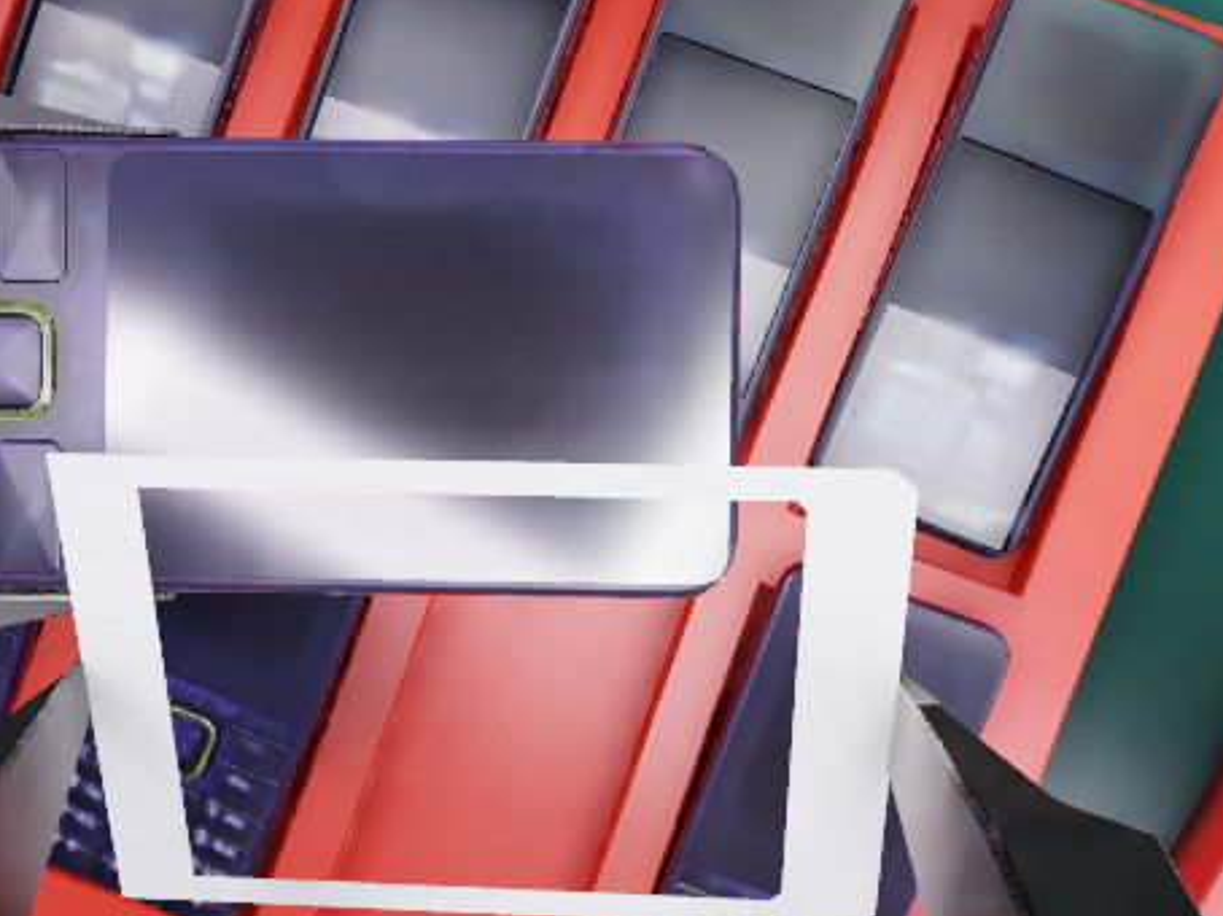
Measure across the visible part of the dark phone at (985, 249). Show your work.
True size ≈ 5.3 cm
Edges: (905, 215), (1125, 309)
Apparent size = √((1125 − 905)² + (309 − 215)²) = 239 px
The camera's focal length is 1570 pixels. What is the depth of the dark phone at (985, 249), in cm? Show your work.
Distance = focal length × true size / apparent size = 1570 × 5.3 / 239 = 34.8 cm
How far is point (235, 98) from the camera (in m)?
0.372
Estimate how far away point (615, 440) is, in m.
0.183
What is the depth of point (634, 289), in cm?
18.3
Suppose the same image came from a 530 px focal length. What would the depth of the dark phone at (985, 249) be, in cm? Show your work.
Distance = focal length × true size / apparent size = 530 × 5.3 / 239 = 11.8 cm
